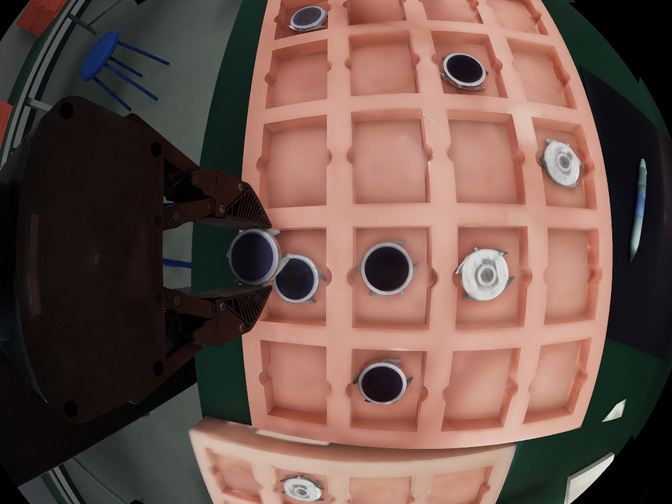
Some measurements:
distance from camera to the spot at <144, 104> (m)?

1.21 m

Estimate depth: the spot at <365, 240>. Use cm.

22 cm

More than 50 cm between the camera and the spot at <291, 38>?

no

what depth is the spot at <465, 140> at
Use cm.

20 cm

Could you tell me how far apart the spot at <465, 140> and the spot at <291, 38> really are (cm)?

21 cm

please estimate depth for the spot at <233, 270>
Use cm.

19 cm

